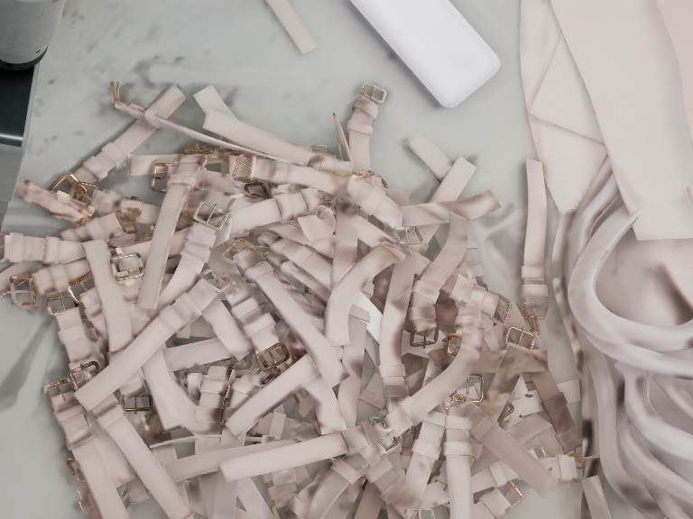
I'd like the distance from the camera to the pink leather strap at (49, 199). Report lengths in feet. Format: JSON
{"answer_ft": 4.9}
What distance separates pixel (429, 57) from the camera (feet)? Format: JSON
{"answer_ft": 5.3}
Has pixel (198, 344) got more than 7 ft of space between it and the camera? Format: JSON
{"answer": false}
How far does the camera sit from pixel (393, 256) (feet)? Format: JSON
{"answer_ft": 4.9}
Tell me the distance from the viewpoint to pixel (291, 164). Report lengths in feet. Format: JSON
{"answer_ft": 5.0}
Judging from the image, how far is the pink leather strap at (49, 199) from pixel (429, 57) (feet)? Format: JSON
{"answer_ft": 1.2}
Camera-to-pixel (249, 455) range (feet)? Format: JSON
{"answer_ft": 4.6}
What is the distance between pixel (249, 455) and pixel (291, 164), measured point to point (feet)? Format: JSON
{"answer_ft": 0.9}
